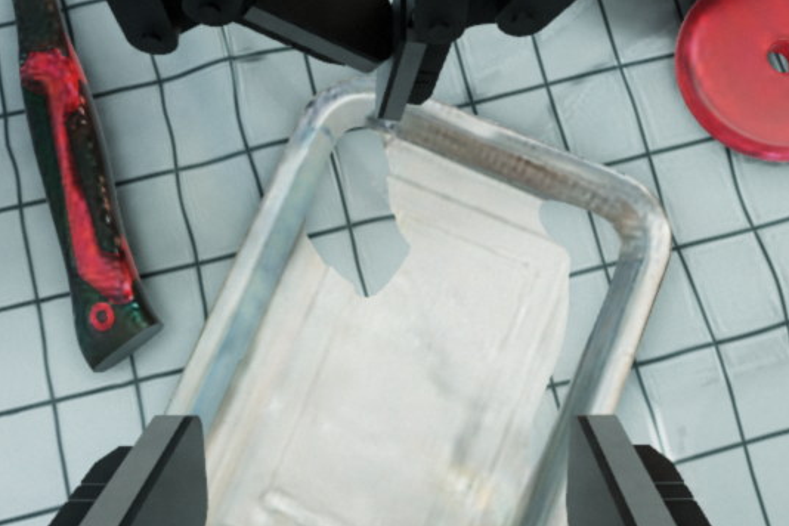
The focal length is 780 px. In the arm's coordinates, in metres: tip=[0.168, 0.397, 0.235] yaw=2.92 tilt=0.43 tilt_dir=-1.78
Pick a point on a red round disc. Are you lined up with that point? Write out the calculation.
Red round disc: pixel (745, 8)
Where the gripper would land: (404, 404)
Error right in the picture ≈ 0.162 m
Error up in the picture ≈ 0.186 m
Picture right, in the arm's axes = (cos(yaw), sin(yaw)) = (cos(2.92), sin(2.92)) = (-0.976, 0.220)
Picture up, in the arm's axes = (-sin(yaw), cos(yaw)) = (-0.220, -0.976)
Move = error right × picture right + error up × picture up = 0.162 × (-0.976, 0.220) + 0.186 × (-0.220, -0.976) = (-0.199, -0.146) m
Target = tip + move = (0.168, 0.397) + (-0.199, -0.146) = (-0.031, 0.251) m
Length of the move = √((-0.199)² + (-0.146)²) = 0.247 m
Lined up (within 0.02 m)? 0.247 ≥ 0.02, so no
